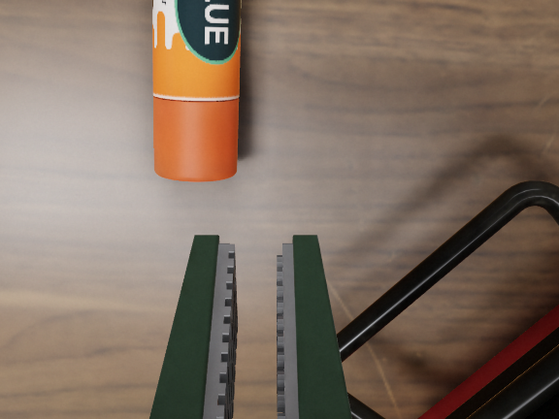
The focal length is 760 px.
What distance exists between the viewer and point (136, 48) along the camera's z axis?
9.92 inches

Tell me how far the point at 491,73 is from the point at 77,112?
0.466 ft

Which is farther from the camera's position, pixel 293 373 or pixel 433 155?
pixel 433 155

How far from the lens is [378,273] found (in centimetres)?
27.6

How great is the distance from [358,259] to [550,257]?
0.071m

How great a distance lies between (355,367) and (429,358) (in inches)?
1.11

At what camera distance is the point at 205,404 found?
0.368 ft

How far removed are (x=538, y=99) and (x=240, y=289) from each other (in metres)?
0.124

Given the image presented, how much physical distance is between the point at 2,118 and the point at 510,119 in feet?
0.574

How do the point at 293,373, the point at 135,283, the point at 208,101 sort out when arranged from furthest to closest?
the point at 135,283 > the point at 208,101 > the point at 293,373

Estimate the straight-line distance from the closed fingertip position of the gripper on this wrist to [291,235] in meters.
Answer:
0.124

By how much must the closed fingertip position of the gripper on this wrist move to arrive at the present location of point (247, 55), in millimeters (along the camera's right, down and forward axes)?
(-6, -68, 106)

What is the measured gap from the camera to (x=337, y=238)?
0.272 m

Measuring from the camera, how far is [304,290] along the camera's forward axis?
0.429 feet

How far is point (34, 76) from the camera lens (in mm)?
253

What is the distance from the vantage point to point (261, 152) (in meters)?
0.263

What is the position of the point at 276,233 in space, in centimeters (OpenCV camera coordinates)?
(-0.1, 0.9, 27.1)

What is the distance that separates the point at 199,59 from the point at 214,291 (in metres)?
0.112

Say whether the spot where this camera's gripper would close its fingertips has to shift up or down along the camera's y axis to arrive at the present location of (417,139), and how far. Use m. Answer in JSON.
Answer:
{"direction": "up", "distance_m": 0.041}

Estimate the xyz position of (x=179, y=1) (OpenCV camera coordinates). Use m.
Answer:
(-0.030, -0.061, 0.223)

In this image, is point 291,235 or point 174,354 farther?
point 291,235

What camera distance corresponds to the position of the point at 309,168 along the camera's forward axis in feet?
0.870

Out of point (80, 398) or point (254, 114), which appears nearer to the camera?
point (254, 114)

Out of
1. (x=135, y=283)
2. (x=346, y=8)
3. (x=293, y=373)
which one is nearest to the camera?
(x=293, y=373)

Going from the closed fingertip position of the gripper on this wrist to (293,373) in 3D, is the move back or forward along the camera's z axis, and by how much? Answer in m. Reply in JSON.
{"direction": "back", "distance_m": 0.031}

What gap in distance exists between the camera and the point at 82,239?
268mm

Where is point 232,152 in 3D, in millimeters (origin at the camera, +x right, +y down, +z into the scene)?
(-15, -18, 242)
